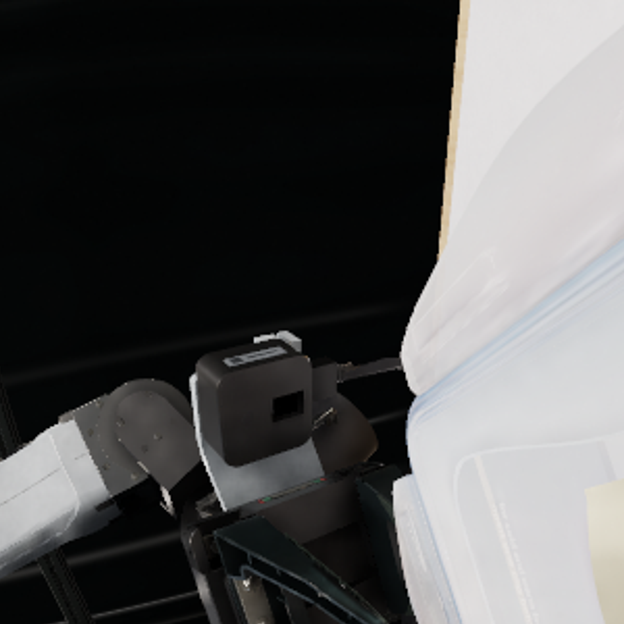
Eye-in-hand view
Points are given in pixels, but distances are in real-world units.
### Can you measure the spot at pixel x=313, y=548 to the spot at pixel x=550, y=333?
17.8 centimetres.

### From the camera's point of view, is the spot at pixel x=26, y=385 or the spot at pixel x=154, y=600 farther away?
The spot at pixel x=154, y=600.

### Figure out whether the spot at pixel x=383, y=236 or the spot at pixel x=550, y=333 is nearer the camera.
The spot at pixel x=550, y=333.

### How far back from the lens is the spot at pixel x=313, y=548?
23.8 centimetres.

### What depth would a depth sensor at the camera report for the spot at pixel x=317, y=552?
23.9 centimetres.

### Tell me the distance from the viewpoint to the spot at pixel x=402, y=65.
98.4 centimetres.

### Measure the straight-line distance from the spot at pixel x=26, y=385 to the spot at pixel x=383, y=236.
73.2 centimetres.

